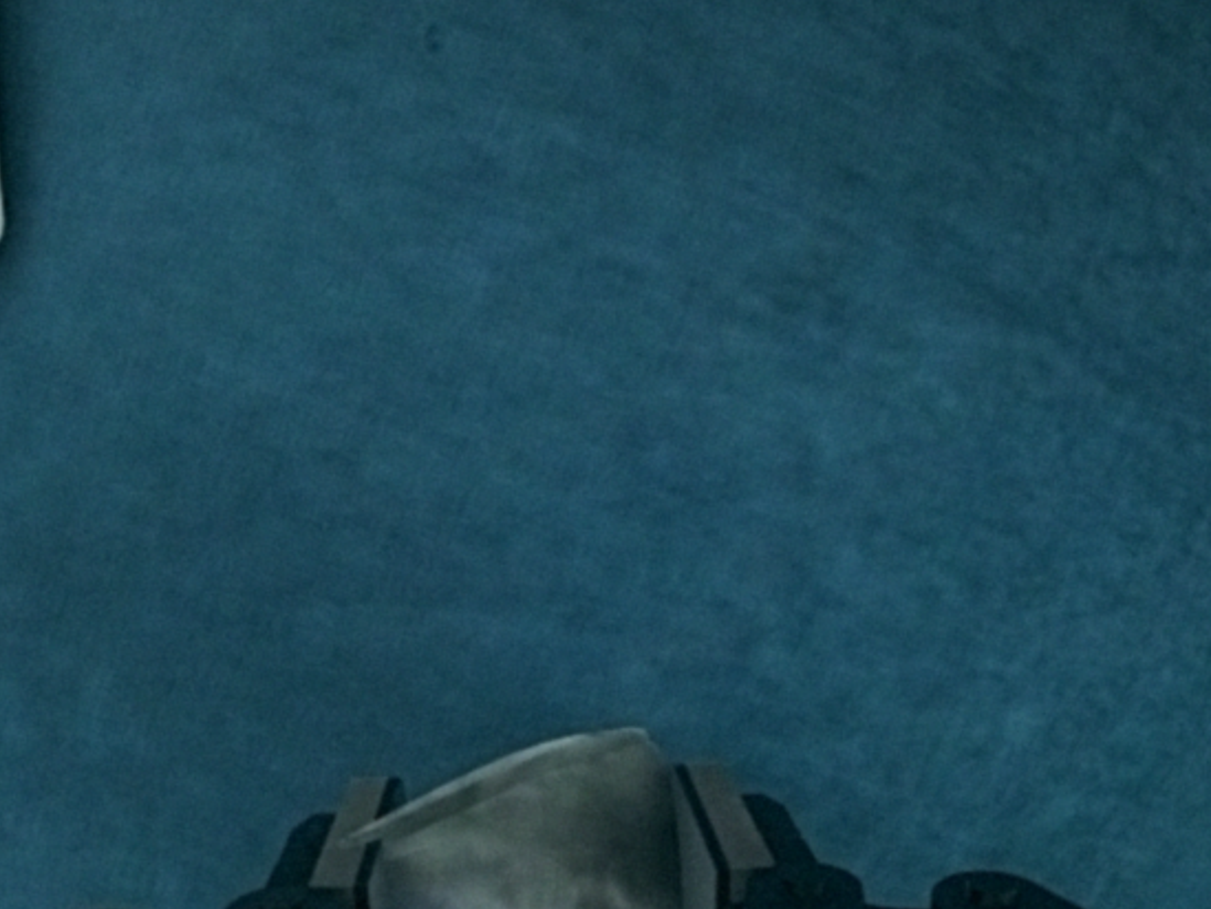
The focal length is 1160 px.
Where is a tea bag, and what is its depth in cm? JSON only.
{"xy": [523, 885], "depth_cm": 13.4}
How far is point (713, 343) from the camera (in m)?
0.24
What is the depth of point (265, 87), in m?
0.23
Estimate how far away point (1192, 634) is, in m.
0.26
